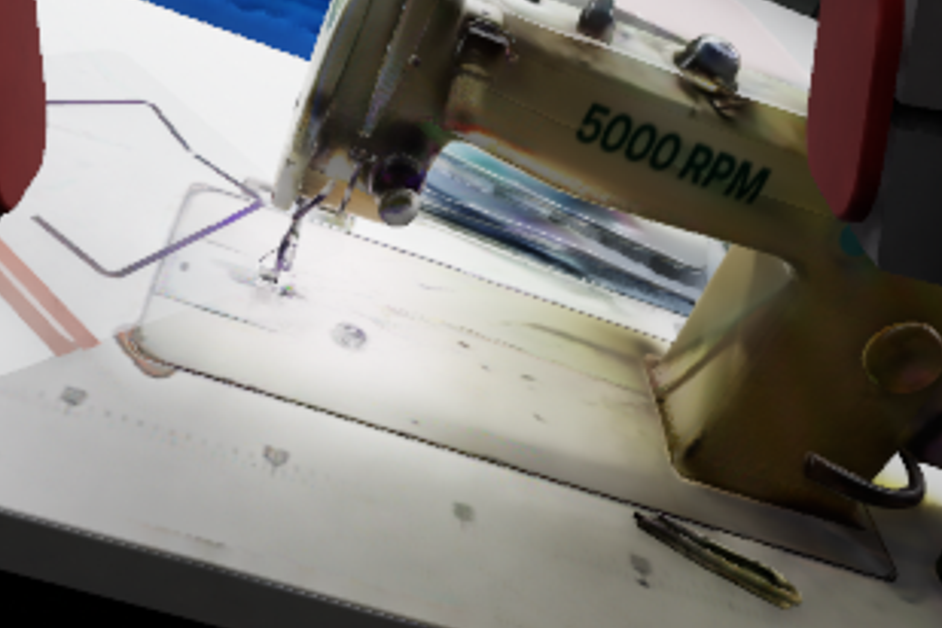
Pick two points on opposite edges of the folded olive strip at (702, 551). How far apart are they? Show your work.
Physical size ~ 10.0 cm
Opposite edges: (634, 517), (801, 601)
Size in the image = sqrt((801 - 634)**2 + (601 - 517)**2) = 187 px
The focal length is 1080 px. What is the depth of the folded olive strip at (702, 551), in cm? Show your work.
Depth = focal length * physical size / size in the image = 1080 * 10.0 / 187 = 57.8 cm
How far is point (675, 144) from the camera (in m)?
0.551
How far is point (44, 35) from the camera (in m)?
0.799
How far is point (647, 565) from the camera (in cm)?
57.8
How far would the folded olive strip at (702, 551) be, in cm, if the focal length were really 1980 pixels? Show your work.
Depth = focal length * physical size / size in the image = 1980 * 10.0 / 187 = 105.9 cm
